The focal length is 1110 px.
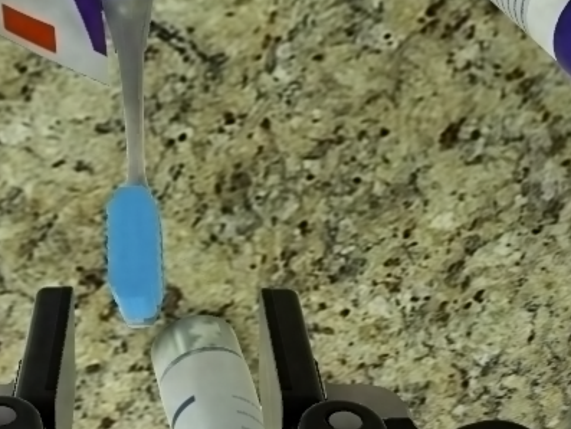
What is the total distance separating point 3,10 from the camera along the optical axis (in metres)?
0.221

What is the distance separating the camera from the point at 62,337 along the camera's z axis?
0.173 m

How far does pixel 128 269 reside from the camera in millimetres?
215

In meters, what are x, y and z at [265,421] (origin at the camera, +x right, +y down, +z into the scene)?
(-0.004, 0.035, 0.190)

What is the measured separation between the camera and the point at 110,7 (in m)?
0.245

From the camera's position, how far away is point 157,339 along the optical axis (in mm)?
475

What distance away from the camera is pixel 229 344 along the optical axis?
0.468m

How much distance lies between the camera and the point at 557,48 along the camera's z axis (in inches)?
12.99

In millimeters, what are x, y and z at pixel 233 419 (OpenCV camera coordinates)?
(-20, 79, 429)

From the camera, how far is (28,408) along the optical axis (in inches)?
5.95

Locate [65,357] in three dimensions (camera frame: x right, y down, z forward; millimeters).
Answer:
(-35, 23, 174)

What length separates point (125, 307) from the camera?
21.7cm
